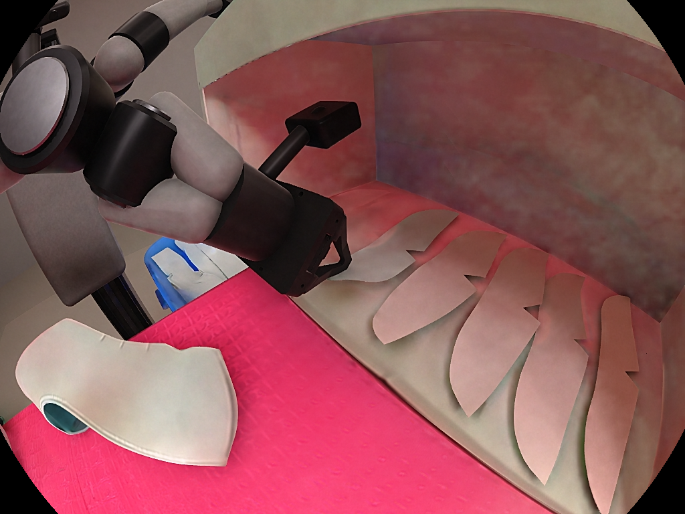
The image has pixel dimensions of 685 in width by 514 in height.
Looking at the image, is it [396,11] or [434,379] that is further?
[434,379]

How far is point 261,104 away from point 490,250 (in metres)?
0.354

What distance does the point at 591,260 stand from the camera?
23.7 centimetres

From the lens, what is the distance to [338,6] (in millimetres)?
69

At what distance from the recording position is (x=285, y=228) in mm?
163

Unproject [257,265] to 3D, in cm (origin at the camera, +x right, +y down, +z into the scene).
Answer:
(-5.8, 0.6, 17.4)

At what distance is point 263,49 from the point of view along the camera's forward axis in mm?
117

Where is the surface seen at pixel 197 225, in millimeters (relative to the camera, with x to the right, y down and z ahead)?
(-77, -17, 125)

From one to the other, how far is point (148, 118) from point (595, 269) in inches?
18.16

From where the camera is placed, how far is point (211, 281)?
69.2cm

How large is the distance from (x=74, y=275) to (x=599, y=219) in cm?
80.9

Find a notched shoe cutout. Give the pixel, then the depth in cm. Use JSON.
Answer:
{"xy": [384, 249], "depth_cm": 30.0}

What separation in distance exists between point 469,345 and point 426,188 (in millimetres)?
301

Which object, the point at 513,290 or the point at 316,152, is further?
the point at 316,152

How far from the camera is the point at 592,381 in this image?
0.138 metres

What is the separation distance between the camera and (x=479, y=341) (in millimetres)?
187

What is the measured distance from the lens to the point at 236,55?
0.143 meters

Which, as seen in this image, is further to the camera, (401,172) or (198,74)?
(401,172)
